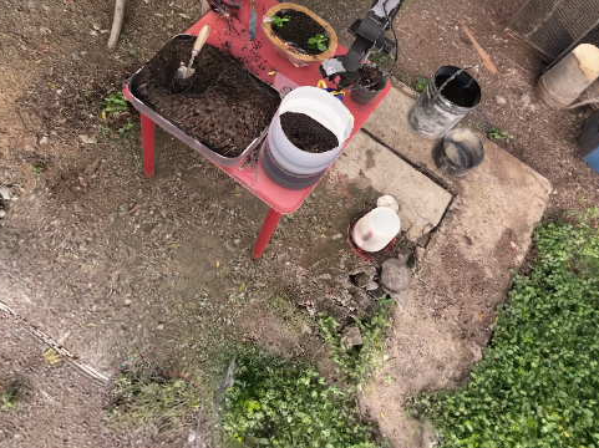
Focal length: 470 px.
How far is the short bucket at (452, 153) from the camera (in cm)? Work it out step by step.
Real span ≈ 29.1 cm
Opposite edges: (441, 170), (476, 135)
Apparent span = √((476 − 441)² + (170 − 135)²) = 49 px
Distance = focal length × real span / apparent span = 470 × 29.1 / 49 = 279.1 cm
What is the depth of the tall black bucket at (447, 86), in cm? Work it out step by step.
Real span ≈ 25.5 cm
Opposite edges: (429, 82), (463, 115)
Apparent span = √((463 − 429)² + (115 − 82)²) = 47 px
Distance = focal length × real span / apparent span = 470 × 25.5 / 47 = 255.0 cm
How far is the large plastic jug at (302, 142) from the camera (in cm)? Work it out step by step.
Real span ≈ 35.5 cm
Opposite edges: (279, 186), (329, 92)
Apparent span = √((329 − 279)² + (186 − 92)²) = 106 px
Distance = focal length × real span / apparent span = 470 × 35.5 / 106 = 157.4 cm
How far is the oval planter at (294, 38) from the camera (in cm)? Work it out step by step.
Real span ≈ 21.6 cm
Opposite edges: (282, 56), (313, 13)
Apparent span = √((313 − 282)² + (56 − 13)²) = 53 px
Distance = focal length × real span / apparent span = 470 × 21.6 / 53 = 191.5 cm
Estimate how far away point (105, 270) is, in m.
2.15
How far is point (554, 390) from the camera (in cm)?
232.9
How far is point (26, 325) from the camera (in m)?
2.01
